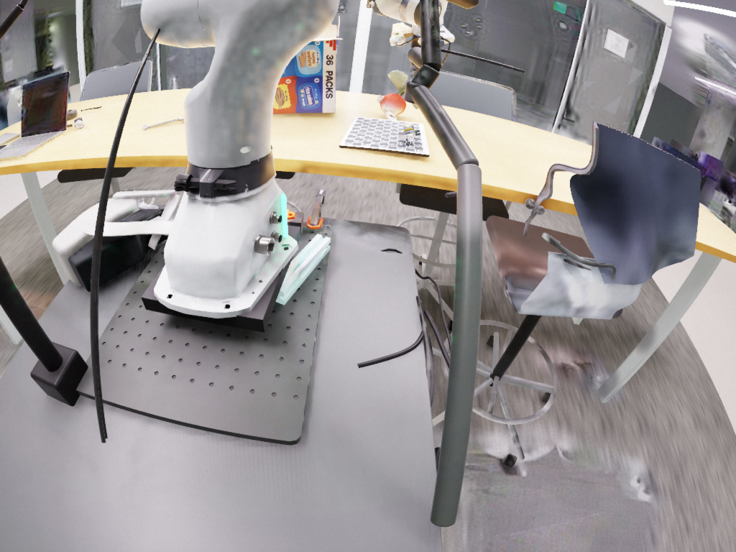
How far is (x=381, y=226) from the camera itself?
0.69 m

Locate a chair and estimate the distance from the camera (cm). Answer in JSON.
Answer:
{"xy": [550, 273], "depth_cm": 71.6}

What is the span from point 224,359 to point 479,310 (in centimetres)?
29.9

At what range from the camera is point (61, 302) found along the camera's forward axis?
0.41 meters

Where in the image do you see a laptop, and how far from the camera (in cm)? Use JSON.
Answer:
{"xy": [52, 108], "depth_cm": 74.0}

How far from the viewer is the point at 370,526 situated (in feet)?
0.90

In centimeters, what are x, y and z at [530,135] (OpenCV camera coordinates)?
(66.6, -57.5, 122.4)

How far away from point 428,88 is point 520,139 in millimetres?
892

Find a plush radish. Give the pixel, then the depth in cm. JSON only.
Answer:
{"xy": [394, 106], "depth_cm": 98.9}

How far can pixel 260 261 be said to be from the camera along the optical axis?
43.1 centimetres

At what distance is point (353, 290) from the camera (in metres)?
0.54

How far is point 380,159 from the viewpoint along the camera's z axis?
0.70 m

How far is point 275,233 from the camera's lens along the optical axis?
1.464 ft

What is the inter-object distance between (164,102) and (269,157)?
1079mm

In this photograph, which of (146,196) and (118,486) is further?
(146,196)

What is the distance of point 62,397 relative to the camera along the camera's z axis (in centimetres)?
28.5

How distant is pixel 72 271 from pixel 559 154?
4.647ft

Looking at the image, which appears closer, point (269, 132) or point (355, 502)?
point (355, 502)

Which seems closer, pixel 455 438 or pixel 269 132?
pixel 455 438

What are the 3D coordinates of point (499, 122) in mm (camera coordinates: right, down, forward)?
(560, -655, 1302)
